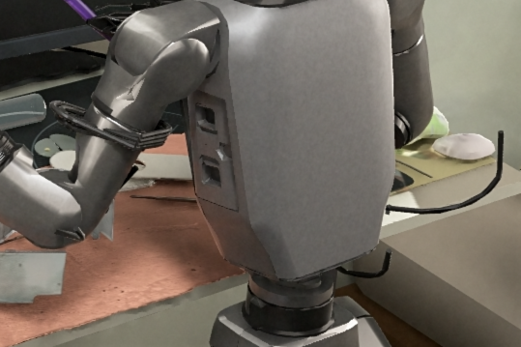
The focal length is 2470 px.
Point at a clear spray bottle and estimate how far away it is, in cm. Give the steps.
Pixel: (27, 107)
Endpoints: (12, 98), (19, 126)
Span in the image = √((19 − 12)² + (126 − 98)²) = 29 px
Real span ≈ 3.3 cm
Distance = focal length × real span / span in the image = 2470 × 3.3 / 29 = 281.1 cm
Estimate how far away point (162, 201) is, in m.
2.73
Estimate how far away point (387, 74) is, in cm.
244.7
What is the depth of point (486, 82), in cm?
371.4
